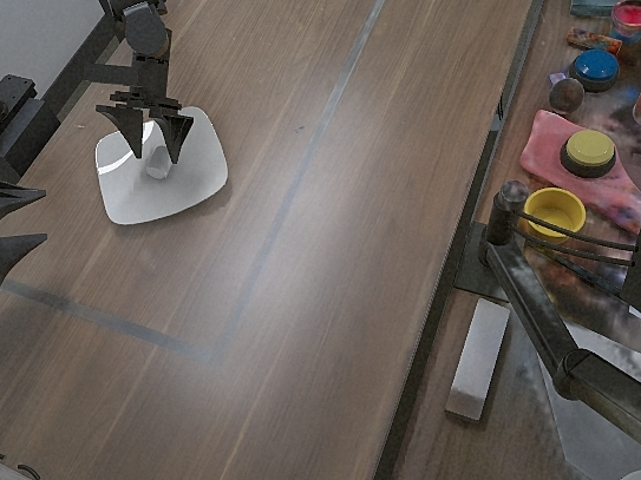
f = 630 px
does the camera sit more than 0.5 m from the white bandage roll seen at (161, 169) Yep.
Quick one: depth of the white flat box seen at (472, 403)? ~0.853 m.
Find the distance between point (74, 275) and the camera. ~0.982 m.
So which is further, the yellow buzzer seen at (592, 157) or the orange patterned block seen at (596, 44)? The orange patterned block.
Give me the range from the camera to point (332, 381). ~0.854 m.
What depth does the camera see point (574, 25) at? ~1.196 m.
